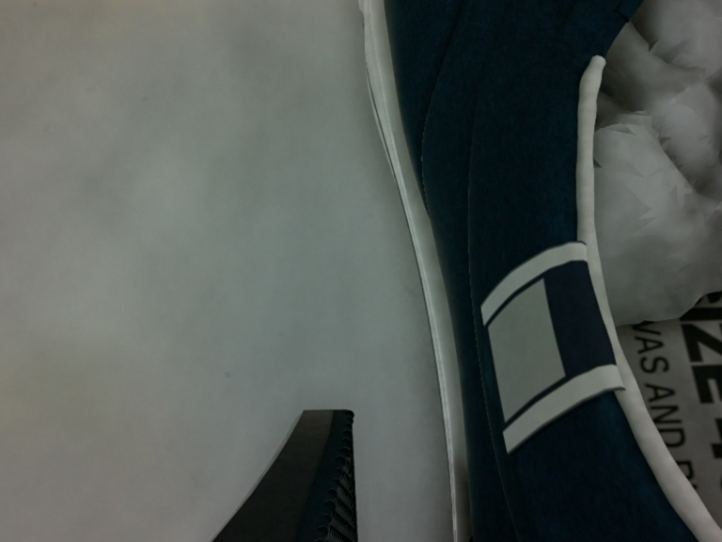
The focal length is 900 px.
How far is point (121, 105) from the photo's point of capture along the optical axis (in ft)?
0.673

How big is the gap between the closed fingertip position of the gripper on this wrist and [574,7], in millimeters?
65

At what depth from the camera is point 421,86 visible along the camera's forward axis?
0.150m

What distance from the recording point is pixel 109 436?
0.522 feet

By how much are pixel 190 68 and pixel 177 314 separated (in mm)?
68

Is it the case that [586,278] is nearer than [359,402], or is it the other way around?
[586,278]

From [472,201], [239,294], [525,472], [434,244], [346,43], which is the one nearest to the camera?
[525,472]

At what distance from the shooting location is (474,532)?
10.9 cm

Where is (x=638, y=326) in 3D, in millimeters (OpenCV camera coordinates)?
(44, 9, 143)

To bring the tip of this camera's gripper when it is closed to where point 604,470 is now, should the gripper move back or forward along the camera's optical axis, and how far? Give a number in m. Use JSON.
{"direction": "back", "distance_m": 0.034}

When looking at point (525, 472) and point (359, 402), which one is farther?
point (359, 402)

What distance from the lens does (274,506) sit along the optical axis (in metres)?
0.090

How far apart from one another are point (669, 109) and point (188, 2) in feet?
0.440

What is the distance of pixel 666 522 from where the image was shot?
78mm

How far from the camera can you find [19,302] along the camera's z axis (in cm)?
17.6

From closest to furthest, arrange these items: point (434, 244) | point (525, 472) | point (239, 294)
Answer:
point (525, 472)
point (434, 244)
point (239, 294)

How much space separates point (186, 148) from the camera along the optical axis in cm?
19.7

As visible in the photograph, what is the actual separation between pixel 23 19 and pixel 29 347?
3.77 inches

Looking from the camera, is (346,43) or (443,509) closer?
(443,509)

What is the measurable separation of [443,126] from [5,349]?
0.305ft

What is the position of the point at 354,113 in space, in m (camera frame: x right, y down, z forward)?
(-0.001, -0.035, 0.201)

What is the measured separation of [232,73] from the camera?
20.9 centimetres

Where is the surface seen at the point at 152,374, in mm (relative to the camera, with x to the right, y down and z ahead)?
(-38, 19, 166)

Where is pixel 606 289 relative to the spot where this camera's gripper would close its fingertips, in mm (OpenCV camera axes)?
(-10, -21, 16)

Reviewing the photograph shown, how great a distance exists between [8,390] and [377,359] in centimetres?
6.8

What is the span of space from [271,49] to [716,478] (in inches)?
5.45
